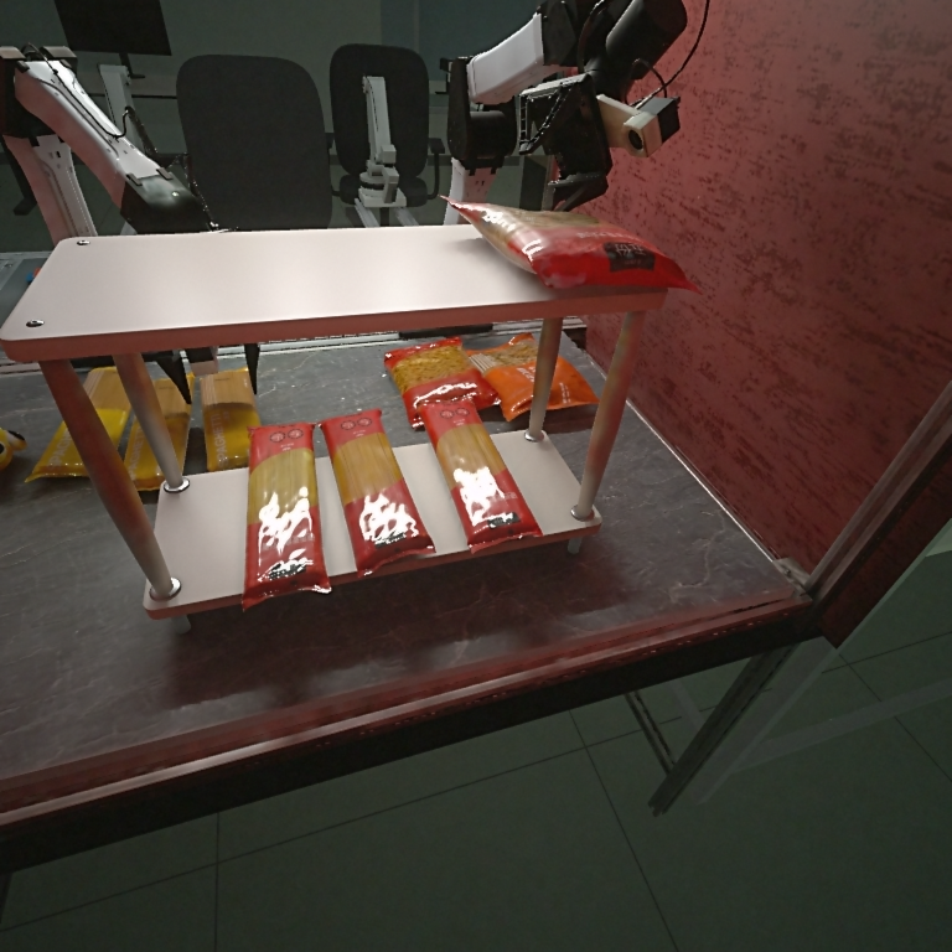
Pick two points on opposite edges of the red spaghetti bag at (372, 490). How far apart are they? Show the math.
True span: about 7.7 cm
Opposite edges: (339, 499), (405, 482)
Span in pixels = sqrt((405 - 339)^2 + (499 - 482)^2) = 68 px
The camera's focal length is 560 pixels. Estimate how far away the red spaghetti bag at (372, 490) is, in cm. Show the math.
Distance from the camera = focal length * true span / span in pixels = 560 * 7.7 / 68 = 63.4 cm
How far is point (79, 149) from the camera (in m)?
0.712
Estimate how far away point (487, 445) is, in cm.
72.0
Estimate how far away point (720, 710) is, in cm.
93.3
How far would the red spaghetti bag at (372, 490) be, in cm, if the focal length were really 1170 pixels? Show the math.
Distance from the camera = focal length * true span / span in pixels = 1170 * 7.7 / 68 = 132.5 cm
